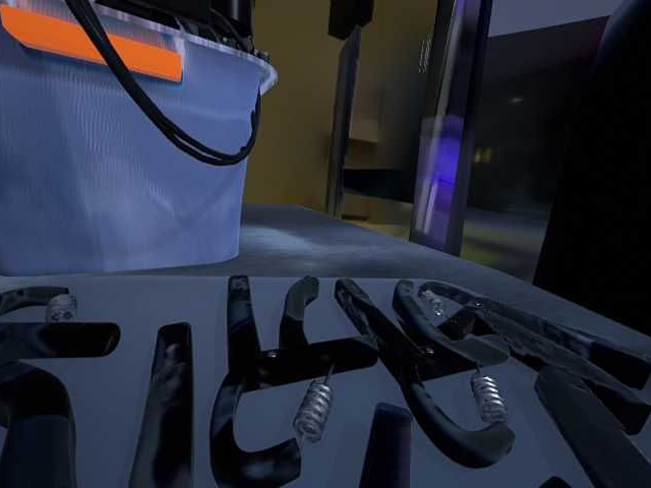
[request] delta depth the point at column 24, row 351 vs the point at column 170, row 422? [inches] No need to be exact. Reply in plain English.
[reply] The point at column 24, row 351 is more remote from the camera than the point at column 170, row 422 by 2 in.
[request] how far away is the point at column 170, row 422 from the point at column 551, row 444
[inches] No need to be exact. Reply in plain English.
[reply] Measured point to point, the point at column 551, row 444 and the point at column 170, row 422 are 6 in apart.
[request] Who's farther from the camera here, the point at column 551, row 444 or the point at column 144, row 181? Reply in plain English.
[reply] Of the point at column 551, row 444 and the point at column 144, row 181, the more remote from the camera is the point at column 144, row 181.
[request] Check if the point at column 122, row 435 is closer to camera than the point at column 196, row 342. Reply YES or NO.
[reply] YES
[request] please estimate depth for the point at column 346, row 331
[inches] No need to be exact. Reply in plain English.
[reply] Along the camera's viewing axis, the point at column 346, row 331 is 7 in out.
